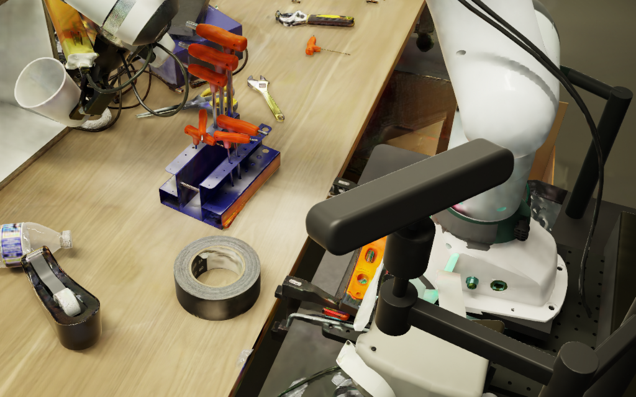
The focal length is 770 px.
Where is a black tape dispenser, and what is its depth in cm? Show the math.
Position in the image: (64, 316)
Opposite edges: (39, 247), (92, 345)
Apparent size = sqrt((92 - 39)^2 + (345 - 247)^2) = 111 px
Real size: about 16.6 cm
Depth = focal length * real size / apparent size = 770 * 16.6 / 111 = 115.2 cm
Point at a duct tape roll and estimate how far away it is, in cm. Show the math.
Position in the image: (234, 296)
Opposite edges: (174, 277), (260, 277)
Apparent size = 260 - 174 = 86 px
Real size: about 12.5 cm
Depth = focal length * real size / apparent size = 770 * 12.5 / 86 = 111.9 cm
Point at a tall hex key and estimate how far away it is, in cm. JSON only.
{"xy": [222, 79], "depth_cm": 124.2}
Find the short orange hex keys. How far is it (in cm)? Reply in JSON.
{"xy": [223, 120], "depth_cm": 123.5}
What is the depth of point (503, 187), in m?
0.97
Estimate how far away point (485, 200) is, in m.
0.98
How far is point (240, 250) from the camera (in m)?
1.17
